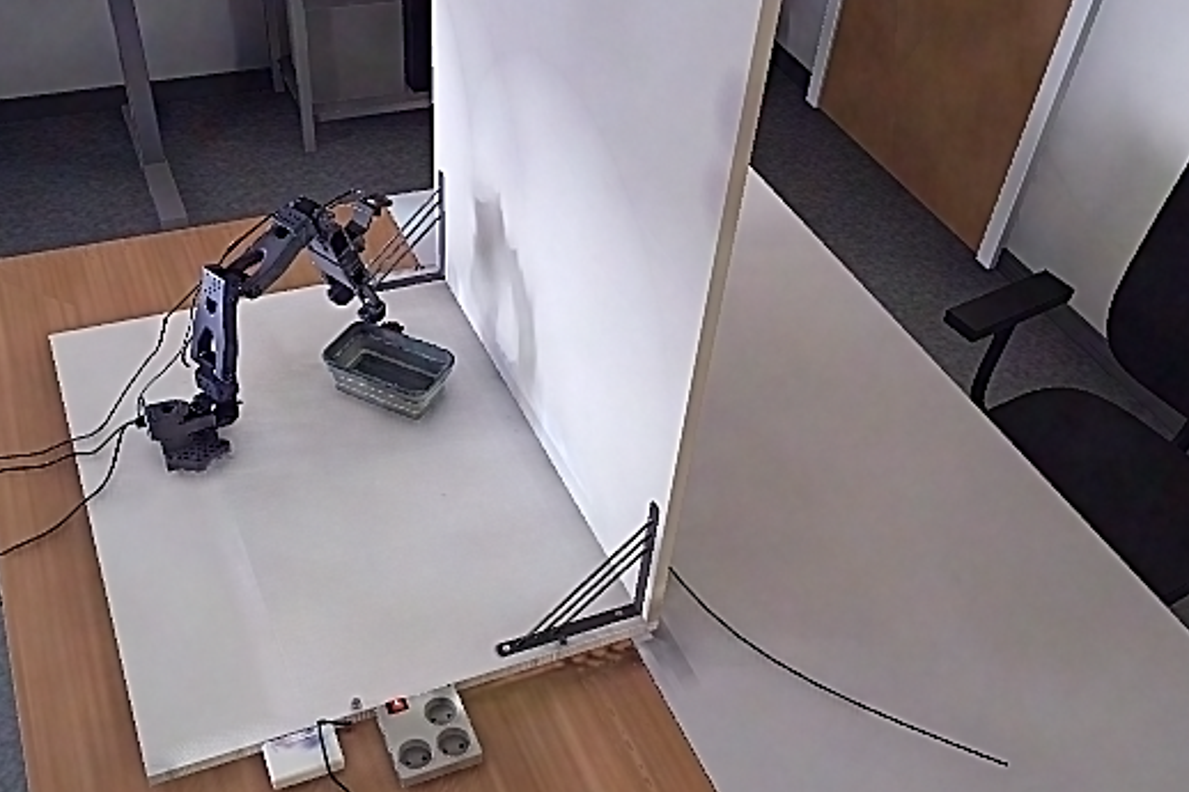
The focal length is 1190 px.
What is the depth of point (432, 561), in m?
1.526
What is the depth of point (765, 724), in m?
1.417
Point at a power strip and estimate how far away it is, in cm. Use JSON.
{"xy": [434, 724], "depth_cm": 137.6}
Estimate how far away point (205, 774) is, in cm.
131.4
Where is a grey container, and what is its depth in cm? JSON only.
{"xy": [375, 361], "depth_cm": 177.9}
